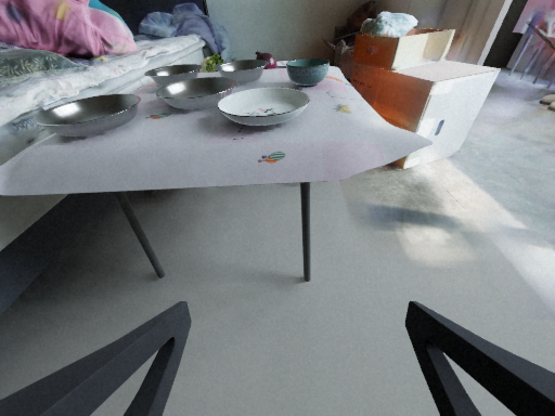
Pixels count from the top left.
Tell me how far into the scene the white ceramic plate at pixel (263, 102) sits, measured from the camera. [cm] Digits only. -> 50.5
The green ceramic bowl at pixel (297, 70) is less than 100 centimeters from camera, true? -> Yes.
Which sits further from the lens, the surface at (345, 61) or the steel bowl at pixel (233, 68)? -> surface at (345, 61)
